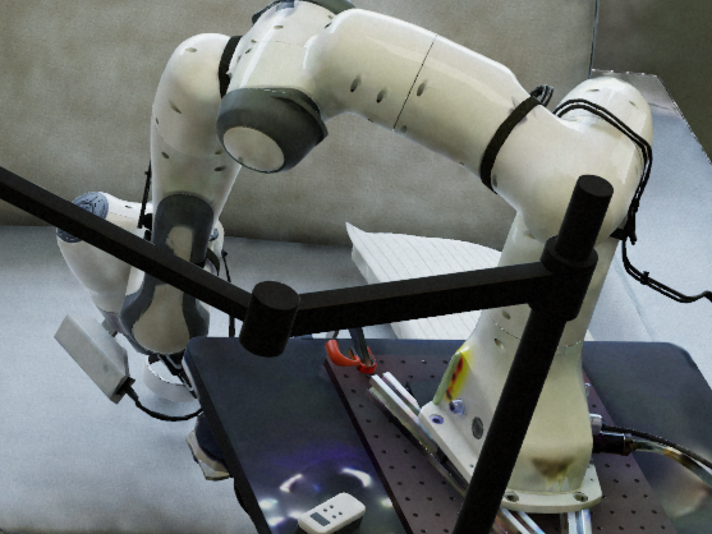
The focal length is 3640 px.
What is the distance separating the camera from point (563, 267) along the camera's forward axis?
3.124 m

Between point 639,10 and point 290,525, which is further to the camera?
point 639,10

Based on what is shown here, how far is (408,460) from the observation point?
382.6 centimetres

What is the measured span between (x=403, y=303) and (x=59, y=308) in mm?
1506

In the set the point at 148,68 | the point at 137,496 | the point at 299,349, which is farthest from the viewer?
the point at 148,68

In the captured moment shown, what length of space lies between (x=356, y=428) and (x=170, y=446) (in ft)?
1.649

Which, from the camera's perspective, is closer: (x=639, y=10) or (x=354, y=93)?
(x=354, y=93)

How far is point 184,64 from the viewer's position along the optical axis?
379.6 centimetres

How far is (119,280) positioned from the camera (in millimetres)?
4107

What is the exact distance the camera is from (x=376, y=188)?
4.763 meters

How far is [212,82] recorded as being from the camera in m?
3.787

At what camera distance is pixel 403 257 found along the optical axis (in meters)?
4.594

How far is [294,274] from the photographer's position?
469.5 centimetres

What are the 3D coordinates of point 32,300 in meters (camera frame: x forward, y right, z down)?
(4.504, -0.399, 0.042)

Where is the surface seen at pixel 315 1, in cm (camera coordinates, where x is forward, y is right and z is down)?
(377.2, -4.2, -27.5)

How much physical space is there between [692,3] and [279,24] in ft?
4.973

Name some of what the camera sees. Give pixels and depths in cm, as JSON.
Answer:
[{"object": "white remote control", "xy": [326, 526], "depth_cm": 367.0}]

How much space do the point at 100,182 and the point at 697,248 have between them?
80.0 centimetres
